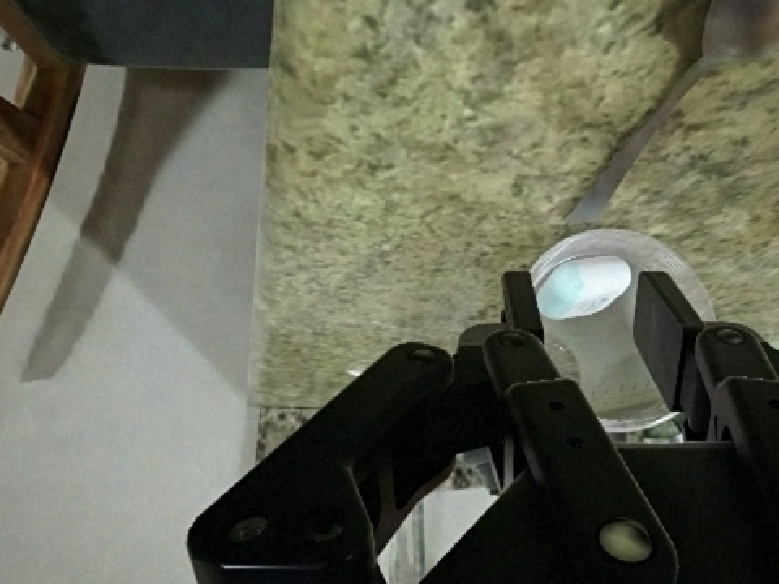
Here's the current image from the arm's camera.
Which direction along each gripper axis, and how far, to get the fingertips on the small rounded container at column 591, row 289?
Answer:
Right by 3.2 cm, down by 5.6 cm, forward by 13.8 cm.
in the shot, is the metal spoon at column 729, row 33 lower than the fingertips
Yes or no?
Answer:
No.
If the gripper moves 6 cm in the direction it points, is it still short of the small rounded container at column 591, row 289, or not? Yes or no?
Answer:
Yes.
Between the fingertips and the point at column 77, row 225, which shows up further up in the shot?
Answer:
The point at column 77, row 225.
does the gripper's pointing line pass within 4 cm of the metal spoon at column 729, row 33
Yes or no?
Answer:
No.
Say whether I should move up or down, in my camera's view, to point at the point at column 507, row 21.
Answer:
Up.
